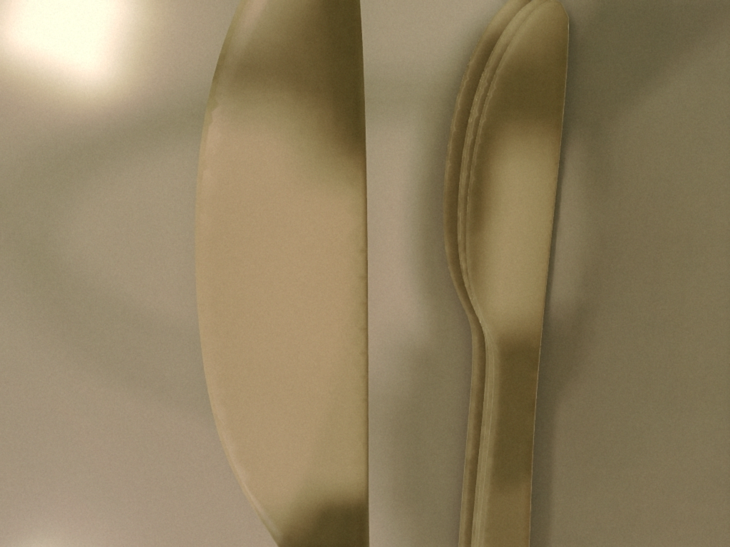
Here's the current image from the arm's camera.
Input: How far into the scene is the spot at column 492, row 469, counting from the camera? Reply in plain English.
Output: As far as I can tell, the spot at column 492, row 469 is 5 in from the camera.
Input: 1 in: is the cream knife at pixel column 275, row 275 farther than that from the camera? Answer yes or no.
Output: yes
Input: Depth estimate for the spot at column 477, row 414, please. Reply in plain English.
Output: The spot at column 477, row 414 has a depth from the camera of 6 in.
Input: Say the depth of the spot at column 269, row 528. Reply in plain English.
Output: In this image, the depth of the spot at column 269, row 528 is roughly 3 in.
Input: Camera-to-spot at column 260, row 439 range? Reply in plain English.
Output: The estimated depth of the spot at column 260, row 439 from the camera is 3 in.
Input: How far is the spot at column 291, row 280 from the spot at column 477, row 414? Reply in plain English.
Output: The spot at column 291, row 280 and the spot at column 477, row 414 sit about 4 in from each other.
Input: Give the 3D distance separating the spot at column 223, row 315 and the spot at column 492, row 469. Reply in plain English.
Output: The spot at column 223, row 315 and the spot at column 492, row 469 are 4 in apart.
